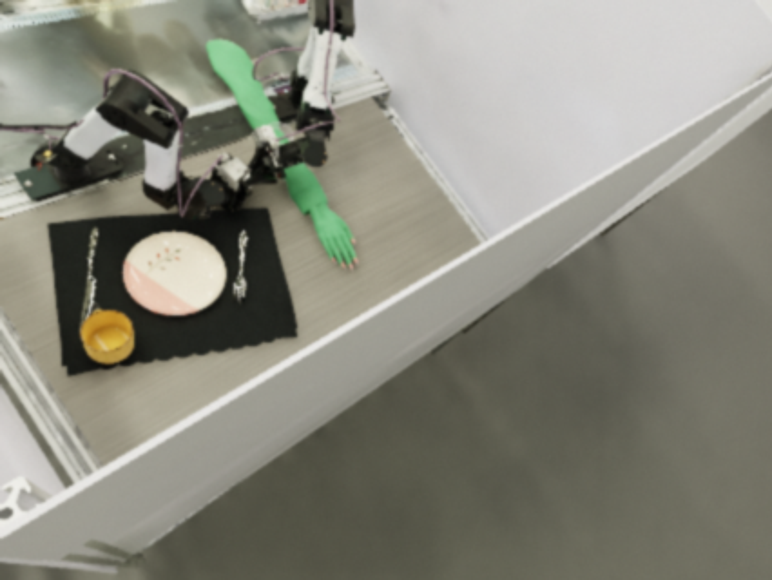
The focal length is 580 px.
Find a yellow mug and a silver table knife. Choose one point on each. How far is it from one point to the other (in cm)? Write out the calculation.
Yellow mug: pixel (106, 334), depth ~ 121.7 cm
Silver table knife: pixel (91, 292), depth ~ 124.2 cm
Difference across the image ~ 9.9 cm
Depth difference = 124.2 - 121.7 = 2.5 cm
Distance = sqrt(difference across the image**2 + depth difference**2) = sqrt(9.9**2 + 2.5**2) = 10.2 cm
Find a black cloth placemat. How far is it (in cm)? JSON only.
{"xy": [229, 319], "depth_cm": 134.3}
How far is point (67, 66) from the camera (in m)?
1.427
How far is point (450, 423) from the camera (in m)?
2.306
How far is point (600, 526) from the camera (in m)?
2.406
